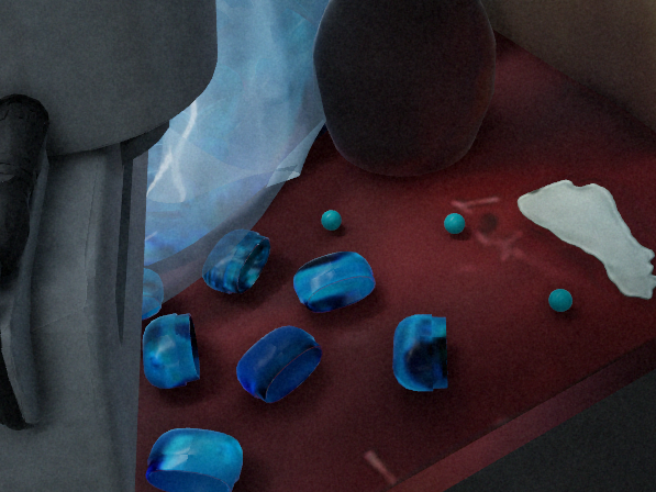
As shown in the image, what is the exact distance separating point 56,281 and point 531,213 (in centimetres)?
30.5

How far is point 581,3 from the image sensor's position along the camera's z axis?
1.552 feet

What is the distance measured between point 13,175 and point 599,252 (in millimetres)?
308

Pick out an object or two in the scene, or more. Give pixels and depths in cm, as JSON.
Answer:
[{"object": "blue cap", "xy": [425, 364], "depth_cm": 34.5}, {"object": "dark brown bottle", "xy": [400, 121], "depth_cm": 42.0}, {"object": "flat white scrap", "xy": [590, 205], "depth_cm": 43.0}]

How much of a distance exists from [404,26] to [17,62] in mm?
253

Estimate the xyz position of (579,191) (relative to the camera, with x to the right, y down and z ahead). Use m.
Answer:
(0.130, -0.028, 0.439)

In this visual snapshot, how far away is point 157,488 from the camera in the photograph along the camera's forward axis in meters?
0.329

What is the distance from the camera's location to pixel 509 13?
21.12 inches

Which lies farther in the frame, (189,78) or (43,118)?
(189,78)

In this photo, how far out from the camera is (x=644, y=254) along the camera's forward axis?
403 mm

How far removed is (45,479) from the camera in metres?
0.183

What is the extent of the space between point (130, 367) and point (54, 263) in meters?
0.051

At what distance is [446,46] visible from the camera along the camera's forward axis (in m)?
0.405

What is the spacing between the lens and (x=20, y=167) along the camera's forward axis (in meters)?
0.168

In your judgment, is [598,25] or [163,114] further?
[598,25]

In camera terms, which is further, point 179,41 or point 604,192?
point 604,192

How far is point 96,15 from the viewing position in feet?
0.576

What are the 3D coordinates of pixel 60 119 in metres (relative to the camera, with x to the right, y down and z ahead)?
(-0.059, -0.028, 0.188)
